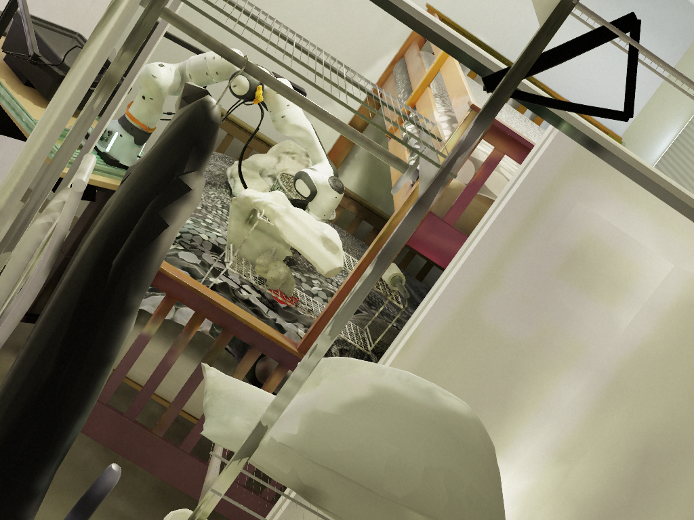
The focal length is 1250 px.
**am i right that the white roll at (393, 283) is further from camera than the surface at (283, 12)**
No.

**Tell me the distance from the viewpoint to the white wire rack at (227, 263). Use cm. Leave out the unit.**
391

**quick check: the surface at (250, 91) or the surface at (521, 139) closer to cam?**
surface at (521, 139)

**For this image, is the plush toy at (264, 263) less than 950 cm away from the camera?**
Yes.

